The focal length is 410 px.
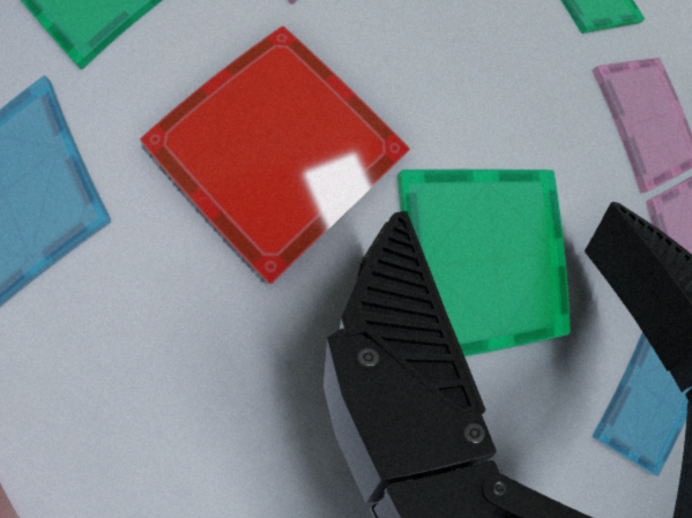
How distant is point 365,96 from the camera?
16.0 cm

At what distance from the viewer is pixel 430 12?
168 millimetres

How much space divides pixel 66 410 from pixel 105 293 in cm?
5.3

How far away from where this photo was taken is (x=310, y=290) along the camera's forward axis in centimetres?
15.2

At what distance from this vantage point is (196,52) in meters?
0.148

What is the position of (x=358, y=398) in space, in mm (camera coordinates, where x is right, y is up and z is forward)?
(2, -28, 81)

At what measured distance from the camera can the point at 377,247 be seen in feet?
0.363

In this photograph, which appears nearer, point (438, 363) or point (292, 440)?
point (438, 363)

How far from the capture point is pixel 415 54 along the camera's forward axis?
6.49 inches

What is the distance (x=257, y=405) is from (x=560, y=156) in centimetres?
17.4

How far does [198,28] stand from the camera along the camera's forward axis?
14.9cm

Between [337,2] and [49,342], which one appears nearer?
[49,342]

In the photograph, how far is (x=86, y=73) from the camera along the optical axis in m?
0.139

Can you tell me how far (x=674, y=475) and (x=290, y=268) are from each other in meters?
0.275

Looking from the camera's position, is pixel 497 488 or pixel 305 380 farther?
pixel 305 380

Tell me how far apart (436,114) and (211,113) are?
0.092 m

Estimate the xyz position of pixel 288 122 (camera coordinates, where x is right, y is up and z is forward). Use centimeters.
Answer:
(-2.2, 5.1, 14.8)
